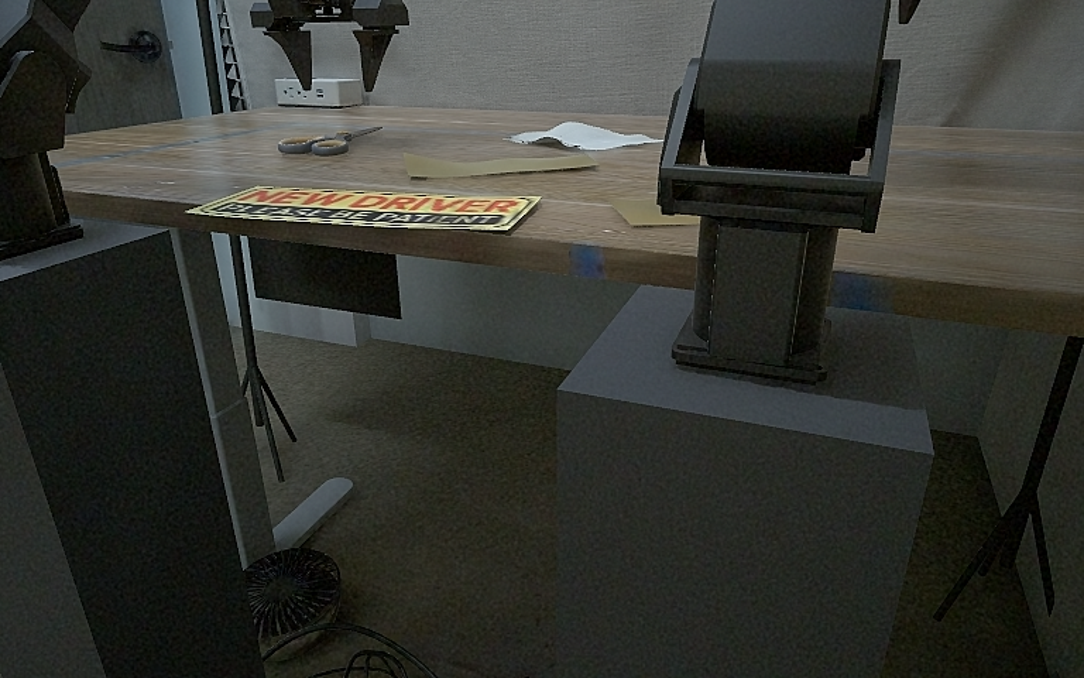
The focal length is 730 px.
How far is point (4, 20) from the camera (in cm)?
46.4
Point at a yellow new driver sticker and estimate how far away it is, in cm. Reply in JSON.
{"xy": [366, 212], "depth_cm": 57.3}
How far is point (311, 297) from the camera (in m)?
1.649
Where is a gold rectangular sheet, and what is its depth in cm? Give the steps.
Position in the image: (531, 164)
Endpoints: (405, 165), (591, 166)
Size in the image = √((591 − 405)² + (166 − 165)²) = 186 px
True size ≈ 18.7 cm
Depth = focal length × true size / size in the image = 730 × 18.7 / 186 = 73.4 cm
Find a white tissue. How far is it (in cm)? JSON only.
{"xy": [575, 136], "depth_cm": 94.0}
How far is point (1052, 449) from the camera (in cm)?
137.7
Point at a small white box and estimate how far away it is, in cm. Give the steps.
Position in the image: (292, 89)
Endpoints: (276, 93), (360, 93)
Size in the image = 360 − 276 = 84 px
True size ≈ 15.3 cm
Depth = focal length × true size / size in the image = 730 × 15.3 / 84 = 133.0 cm
